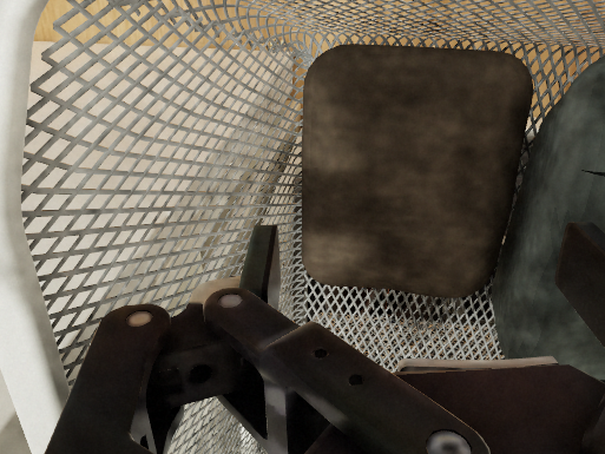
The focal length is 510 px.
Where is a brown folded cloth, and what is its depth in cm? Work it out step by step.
Location: (452, 168)
Edges: (406, 292), (420, 47)
Size in the image = √((420 − 406)² + (292 − 47)²) = 245 px
Real size ≈ 10.2 cm
Depth = focal length × real size / size in the image = 510 × 10.2 / 245 = 21.2 cm
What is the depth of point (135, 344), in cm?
9.9
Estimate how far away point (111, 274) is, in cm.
33.4
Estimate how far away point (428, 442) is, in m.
0.072
